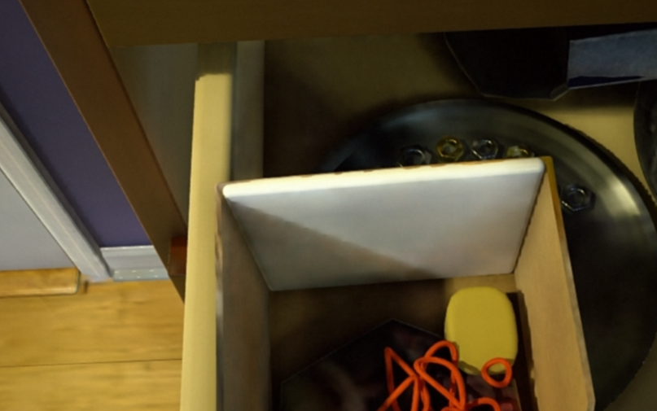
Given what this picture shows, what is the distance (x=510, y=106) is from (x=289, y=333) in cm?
11.5

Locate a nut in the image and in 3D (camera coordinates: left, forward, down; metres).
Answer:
[411, 151], at (-0.029, 0.327, -0.019)

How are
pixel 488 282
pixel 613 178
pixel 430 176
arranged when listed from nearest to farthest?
pixel 430 176 < pixel 488 282 < pixel 613 178

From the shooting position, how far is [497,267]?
287mm

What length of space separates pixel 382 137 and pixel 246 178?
6.5 centimetres

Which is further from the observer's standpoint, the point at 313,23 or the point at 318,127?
the point at 318,127

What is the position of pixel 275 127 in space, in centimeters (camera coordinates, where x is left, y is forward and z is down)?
(2.0, 34.2, -2.9)

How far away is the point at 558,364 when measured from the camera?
0.232m

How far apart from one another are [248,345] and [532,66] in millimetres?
146

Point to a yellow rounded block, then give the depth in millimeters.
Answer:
(479, 316), 268 millimeters

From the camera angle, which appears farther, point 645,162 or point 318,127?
point 318,127

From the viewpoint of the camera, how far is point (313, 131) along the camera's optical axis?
340 millimetres

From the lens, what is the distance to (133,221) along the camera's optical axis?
1.268 m

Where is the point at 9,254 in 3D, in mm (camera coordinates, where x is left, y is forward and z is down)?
(461, 1344, 71)

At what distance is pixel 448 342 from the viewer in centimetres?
26.3

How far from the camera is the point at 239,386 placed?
22.8 centimetres

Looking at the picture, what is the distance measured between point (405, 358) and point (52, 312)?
3.936 ft

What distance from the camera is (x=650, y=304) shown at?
0.966 feet

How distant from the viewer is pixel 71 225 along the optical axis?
1231 mm
